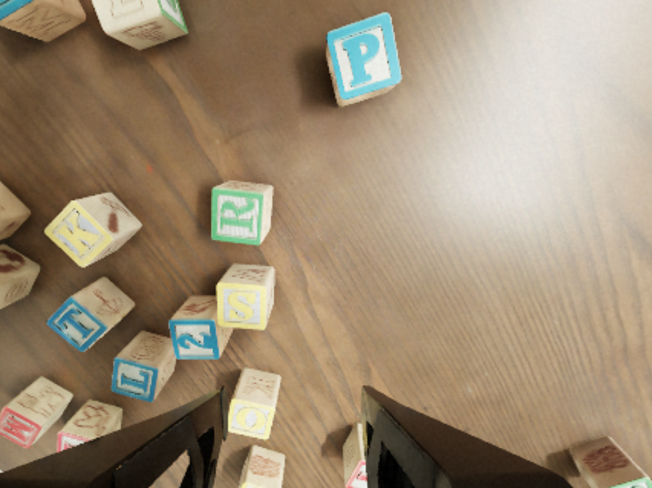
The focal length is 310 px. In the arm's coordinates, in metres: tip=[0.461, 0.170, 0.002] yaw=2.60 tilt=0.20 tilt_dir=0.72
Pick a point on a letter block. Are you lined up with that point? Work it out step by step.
Letter block: at (250, 219)
Spot straight below the gripper: (306, 291)
Offset right in the picture ≈ -0.029 m
Offset up in the picture ≈ 0.058 m
Picture right, in the arm's axes = (cos(yaw), sin(yaw)) = (cos(2.60), sin(2.60)) = (-0.857, 0.516)
Picture up, in the arm's axes = (-sin(yaw), cos(yaw)) = (-0.516, -0.857)
Move = offset right * picture right + offset up * picture up = -0.029 * (-0.857, 0.516) + 0.058 * (-0.516, -0.857) = (-0.005, -0.065) m
Goal = tip + move = (0.461, 0.170) + (-0.005, -0.065) = (0.456, 0.105) m
Length of the move = sqrt((-0.005)^2 + (-0.065)^2) = 0.065 m
Lined up (within 0.02 m)? 0.065 >= 0.02, so no
